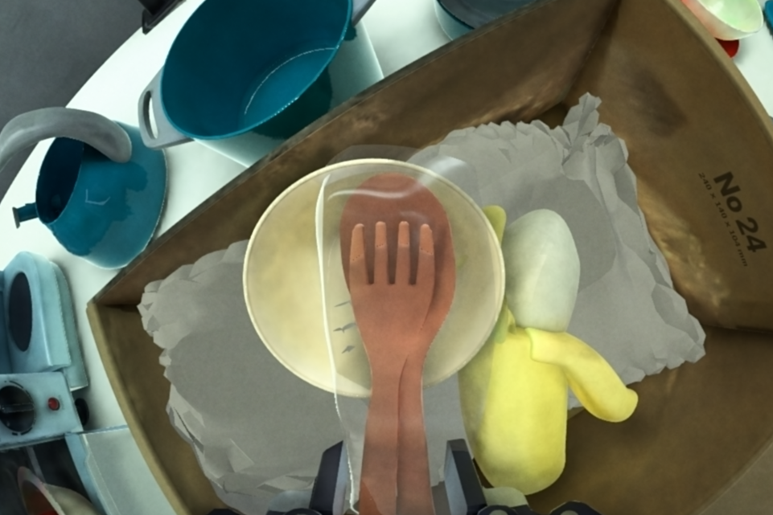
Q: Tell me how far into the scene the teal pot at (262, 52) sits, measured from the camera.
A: It's roughly 22.4 cm from the lens.
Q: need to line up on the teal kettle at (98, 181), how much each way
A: The offset is 19.7 cm left and 11.1 cm up.
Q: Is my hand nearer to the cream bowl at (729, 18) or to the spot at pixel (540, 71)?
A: The spot at pixel (540, 71) is nearer.
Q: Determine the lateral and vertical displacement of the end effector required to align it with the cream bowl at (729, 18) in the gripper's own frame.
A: Aligning the claw with the cream bowl at (729, 18) in gripper coordinates takes 28.1 cm right and 25.1 cm up.
